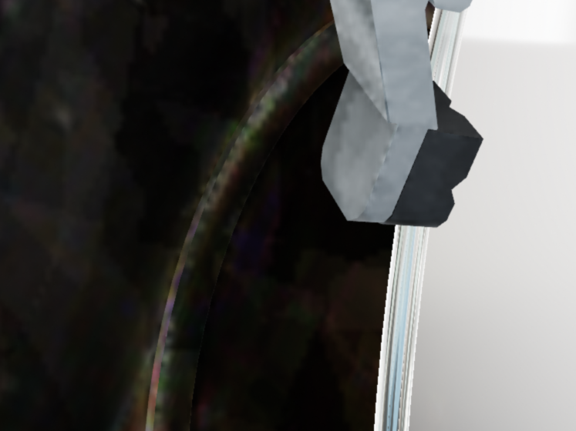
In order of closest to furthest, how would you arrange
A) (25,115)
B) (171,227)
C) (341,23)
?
(341,23) → (25,115) → (171,227)

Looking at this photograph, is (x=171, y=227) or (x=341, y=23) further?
(x=171, y=227)

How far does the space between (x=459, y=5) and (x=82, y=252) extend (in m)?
0.116

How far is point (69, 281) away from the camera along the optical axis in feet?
0.689

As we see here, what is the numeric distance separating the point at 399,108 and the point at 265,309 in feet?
0.435

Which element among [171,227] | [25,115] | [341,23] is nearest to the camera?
[341,23]

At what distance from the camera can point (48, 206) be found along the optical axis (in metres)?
0.206

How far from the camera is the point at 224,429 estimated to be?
0.245 m

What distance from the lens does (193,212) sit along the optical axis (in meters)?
0.237

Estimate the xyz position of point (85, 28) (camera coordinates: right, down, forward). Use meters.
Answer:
(-0.042, -0.039, 0.214)

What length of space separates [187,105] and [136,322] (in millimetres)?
52

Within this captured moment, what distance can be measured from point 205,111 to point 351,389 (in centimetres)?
9.4

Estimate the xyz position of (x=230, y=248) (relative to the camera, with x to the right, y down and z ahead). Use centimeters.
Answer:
(-1.4, 0.8, 24.6)

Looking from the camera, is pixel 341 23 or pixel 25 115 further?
pixel 25 115

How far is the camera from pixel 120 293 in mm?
220

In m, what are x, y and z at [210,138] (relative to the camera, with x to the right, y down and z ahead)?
(-0.018, -0.018, 0.241)

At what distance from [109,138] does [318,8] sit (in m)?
0.082

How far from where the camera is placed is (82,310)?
0.213 metres

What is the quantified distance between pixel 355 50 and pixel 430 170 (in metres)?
0.020

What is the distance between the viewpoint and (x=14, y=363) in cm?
20.0

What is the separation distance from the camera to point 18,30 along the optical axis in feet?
0.661

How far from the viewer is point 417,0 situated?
12.1 centimetres
